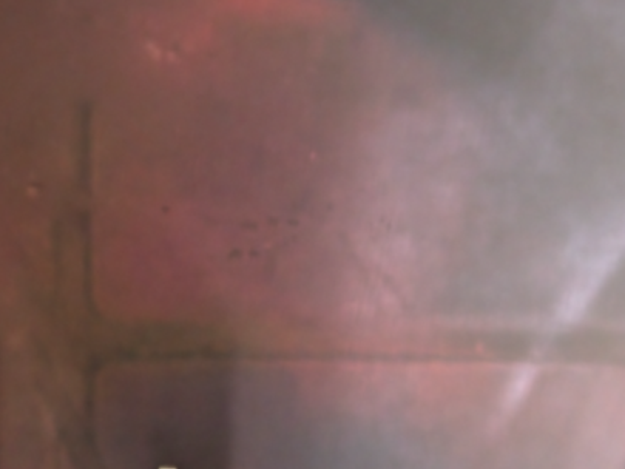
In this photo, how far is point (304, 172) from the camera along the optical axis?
19.5 cm

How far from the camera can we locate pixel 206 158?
19.4cm

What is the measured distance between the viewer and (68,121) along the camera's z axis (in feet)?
0.632

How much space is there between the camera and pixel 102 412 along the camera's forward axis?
0.196 metres

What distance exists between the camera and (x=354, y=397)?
0.650 ft

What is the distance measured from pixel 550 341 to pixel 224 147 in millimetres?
53

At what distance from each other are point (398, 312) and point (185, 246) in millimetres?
31

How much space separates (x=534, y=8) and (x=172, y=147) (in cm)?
5.2

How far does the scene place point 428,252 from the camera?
0.647ft

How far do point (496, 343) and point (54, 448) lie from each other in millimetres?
63

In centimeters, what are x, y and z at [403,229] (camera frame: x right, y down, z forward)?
(1.2, -0.1, 19.7)

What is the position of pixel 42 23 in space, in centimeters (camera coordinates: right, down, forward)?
(-3.6, -2.8, 19.1)

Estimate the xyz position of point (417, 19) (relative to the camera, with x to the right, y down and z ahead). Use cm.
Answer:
(1.4, -2.9, 19.5)

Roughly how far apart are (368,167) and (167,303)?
0.033 meters

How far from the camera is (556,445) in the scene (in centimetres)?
20.0

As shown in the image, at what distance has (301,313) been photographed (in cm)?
19.7

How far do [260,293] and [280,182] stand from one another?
0.016 m

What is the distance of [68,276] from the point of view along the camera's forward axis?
0.194m
